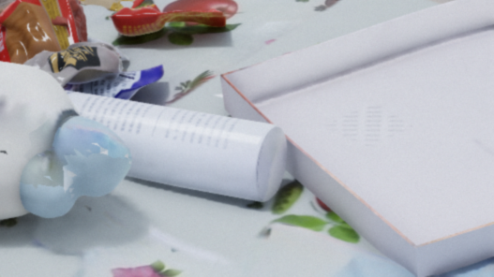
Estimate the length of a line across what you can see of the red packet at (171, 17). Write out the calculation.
Real size ≈ 9.2 cm
Opposite edges: (112, 23), (222, 12)
Size in the image = √((222 − 112)² + (23 − 12)²) = 111 px
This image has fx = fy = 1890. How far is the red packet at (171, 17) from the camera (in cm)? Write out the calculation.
Distance from the camera = focal length × real size ÷ size in the image = 1890 × 9.2 ÷ 111 = 156.6 cm
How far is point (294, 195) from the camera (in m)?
1.358
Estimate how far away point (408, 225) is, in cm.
130.5
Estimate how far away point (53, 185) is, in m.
1.270
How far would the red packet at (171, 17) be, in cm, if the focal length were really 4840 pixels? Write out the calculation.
Distance from the camera = focal length × real size ÷ size in the image = 4840 × 9.2 ÷ 111 = 401.2 cm
